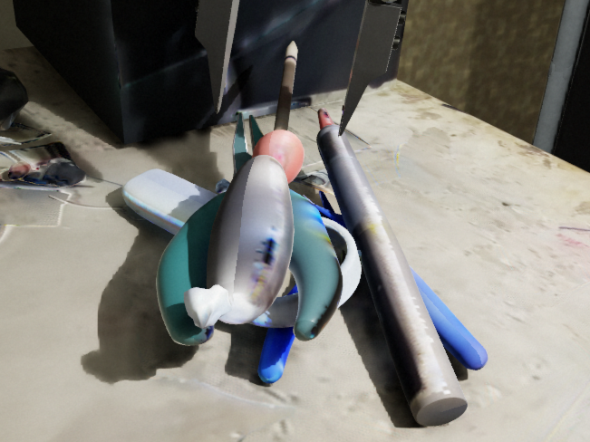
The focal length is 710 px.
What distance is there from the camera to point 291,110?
0.48 meters

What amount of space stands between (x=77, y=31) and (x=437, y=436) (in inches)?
12.59

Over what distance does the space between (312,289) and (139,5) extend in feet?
0.68

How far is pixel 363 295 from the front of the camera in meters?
0.31

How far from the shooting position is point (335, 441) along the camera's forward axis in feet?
0.78

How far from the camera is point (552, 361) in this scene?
0.914 feet

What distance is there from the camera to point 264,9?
42.5 centimetres

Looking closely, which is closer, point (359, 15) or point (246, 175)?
point (246, 175)

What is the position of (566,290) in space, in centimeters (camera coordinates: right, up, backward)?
(12.1, -3.1, -32.0)

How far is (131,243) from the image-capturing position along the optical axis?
1.088 ft

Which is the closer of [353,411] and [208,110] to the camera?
[353,411]

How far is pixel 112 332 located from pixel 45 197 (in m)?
0.12

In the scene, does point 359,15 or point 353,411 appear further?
point 359,15

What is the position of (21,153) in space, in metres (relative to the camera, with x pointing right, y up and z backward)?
(-0.157, 0.039, -0.404)

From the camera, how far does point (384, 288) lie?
275 millimetres

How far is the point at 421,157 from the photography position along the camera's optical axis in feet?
1.41

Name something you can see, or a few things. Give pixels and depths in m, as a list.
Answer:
- long grey rod [383,265]: 0.282 m
- green handled needle nose pliers [311,250]: 0.264 m

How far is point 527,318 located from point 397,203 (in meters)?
0.10
